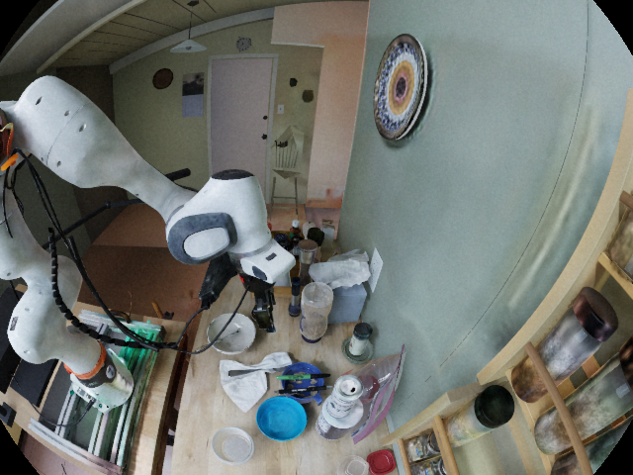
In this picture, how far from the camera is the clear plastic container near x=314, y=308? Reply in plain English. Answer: I'd say 23.6 inches.
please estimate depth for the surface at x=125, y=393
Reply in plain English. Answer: It's 17.0 inches away.
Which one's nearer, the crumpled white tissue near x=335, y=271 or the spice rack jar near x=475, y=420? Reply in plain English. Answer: The spice rack jar is in front.
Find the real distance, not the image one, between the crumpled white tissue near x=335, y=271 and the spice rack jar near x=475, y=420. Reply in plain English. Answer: Close to 21.1 inches.
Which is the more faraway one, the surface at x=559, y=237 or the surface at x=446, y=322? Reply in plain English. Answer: The surface at x=446, y=322 is the more distant one.
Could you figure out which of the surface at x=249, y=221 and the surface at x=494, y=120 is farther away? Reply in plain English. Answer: That's the surface at x=249, y=221.
